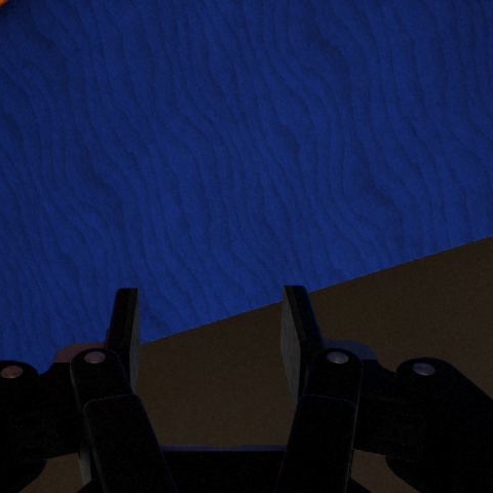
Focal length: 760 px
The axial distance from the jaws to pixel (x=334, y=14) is 4.4 inches.
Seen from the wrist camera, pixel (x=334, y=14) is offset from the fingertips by 2.0 inches right.
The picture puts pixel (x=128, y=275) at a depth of 12.9 inches.
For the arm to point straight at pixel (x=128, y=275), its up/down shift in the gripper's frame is 1.3 inches down.
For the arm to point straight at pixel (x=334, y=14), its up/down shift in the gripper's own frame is 2.9 inches up.
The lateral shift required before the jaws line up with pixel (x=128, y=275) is 1.3 inches left.
